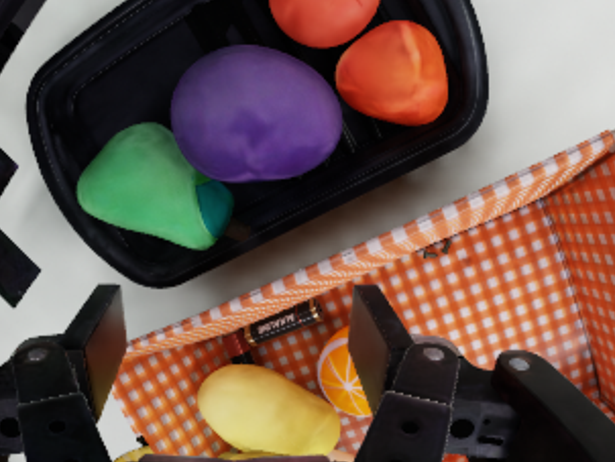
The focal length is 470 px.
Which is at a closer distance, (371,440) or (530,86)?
(371,440)

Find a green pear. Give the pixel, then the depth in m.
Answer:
(141, 155), 0.218 m

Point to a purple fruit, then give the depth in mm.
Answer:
(277, 94), 197 mm

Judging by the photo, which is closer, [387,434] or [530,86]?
[387,434]

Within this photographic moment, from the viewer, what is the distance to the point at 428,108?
0.670 ft

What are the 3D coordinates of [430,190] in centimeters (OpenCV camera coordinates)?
(7.4, -2.4, 27.6)

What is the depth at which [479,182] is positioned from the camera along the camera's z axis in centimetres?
27.4

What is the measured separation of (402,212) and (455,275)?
49mm

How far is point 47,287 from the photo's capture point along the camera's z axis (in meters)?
0.305

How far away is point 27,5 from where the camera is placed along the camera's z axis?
923 millimetres

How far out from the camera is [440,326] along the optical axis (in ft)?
0.873

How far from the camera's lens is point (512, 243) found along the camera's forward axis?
0.819 feet

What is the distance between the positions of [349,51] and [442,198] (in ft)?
0.352

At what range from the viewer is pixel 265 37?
0.249 meters

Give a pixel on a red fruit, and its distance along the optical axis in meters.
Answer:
[392,68], 0.202 meters

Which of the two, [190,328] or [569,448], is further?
[190,328]

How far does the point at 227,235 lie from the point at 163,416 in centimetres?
10.6

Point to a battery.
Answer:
(282,318)

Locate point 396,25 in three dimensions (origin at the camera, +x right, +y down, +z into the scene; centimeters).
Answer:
(4.4, -9.6, 20.7)

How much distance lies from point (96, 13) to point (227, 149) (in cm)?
13.9

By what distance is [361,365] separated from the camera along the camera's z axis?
0.398 ft
